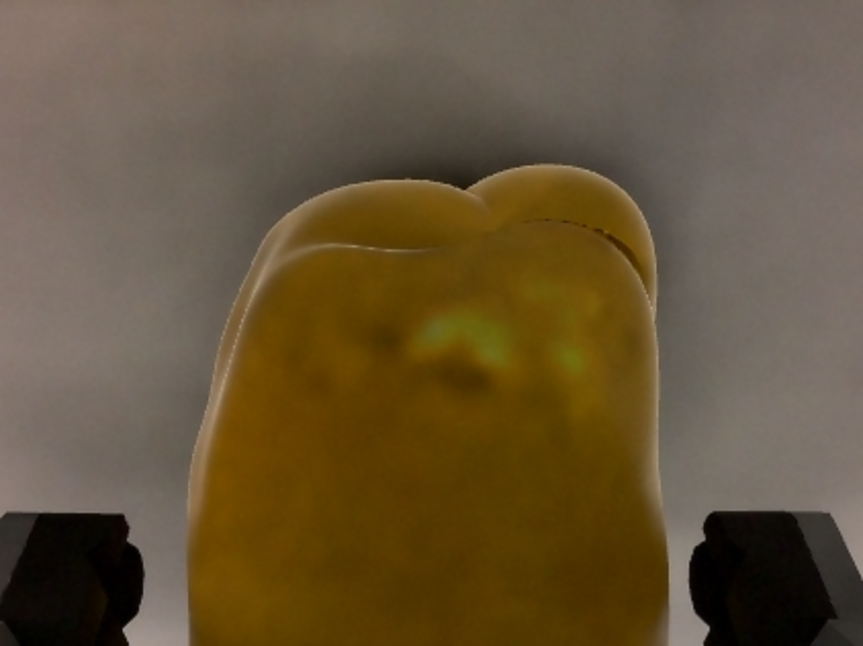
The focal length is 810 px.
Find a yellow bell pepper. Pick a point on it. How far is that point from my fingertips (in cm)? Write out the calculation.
Where the fingertips would meet: pixel (416, 530), depth ≈ 11.2 cm
Yellow bell pepper: pixel (401, 538), depth ≈ 8.6 cm
Ahead = object depth − fingertip depth = 8.6 − 11.2 = -2.6 cm
Right of the fingertips ≈ -0.1 cm
Down from the fingertips ≈ -0.4 cm
Distance = √(ahead² + right² + down²) = √((-2.6)² + (-0.1)² + (-0.4)²) = 2.6 cm
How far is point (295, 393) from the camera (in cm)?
8.1
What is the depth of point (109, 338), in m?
0.138
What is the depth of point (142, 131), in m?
0.113
